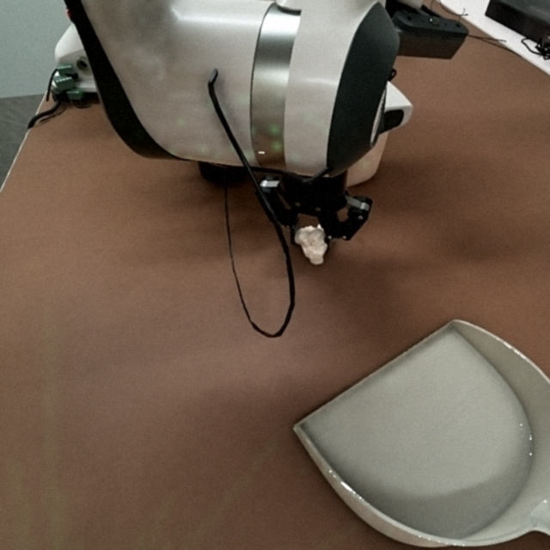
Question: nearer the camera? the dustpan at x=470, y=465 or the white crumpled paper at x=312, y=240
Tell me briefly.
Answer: Looks like the dustpan.

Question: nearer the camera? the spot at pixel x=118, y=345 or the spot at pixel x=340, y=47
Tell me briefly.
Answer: Looks like the spot at pixel x=340, y=47.

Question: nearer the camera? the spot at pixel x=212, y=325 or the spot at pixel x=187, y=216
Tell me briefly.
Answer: Looks like the spot at pixel x=212, y=325.

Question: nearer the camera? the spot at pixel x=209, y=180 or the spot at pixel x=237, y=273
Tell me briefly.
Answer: Looks like the spot at pixel x=237, y=273.

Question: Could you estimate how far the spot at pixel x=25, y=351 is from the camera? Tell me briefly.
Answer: 0.421 m, roughly.

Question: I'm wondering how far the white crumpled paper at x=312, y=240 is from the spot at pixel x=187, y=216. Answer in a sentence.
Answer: I'd say 0.205 m.

